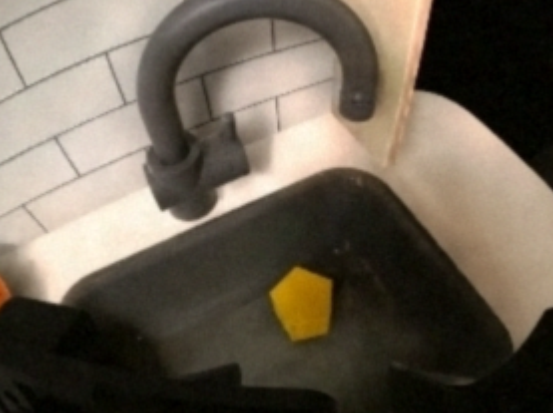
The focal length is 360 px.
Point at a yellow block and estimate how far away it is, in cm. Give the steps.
Location: (292, 304)
Opposite edges: (271, 302), (331, 306)
Size in pixels = sqrt((331 - 271)^2 + (306 - 302)^2) = 60 px
Actual size: about 3.6 cm
Distance = focal length * actual size / size in pixels = 360 * 3.6 / 60 = 21.6 cm
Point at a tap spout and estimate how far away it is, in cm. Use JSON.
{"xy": [322, 8], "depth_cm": 14.2}
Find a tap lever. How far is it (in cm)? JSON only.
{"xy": [230, 146], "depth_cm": 21.3}
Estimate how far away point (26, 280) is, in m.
0.193
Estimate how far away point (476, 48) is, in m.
1.356
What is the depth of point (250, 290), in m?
0.256
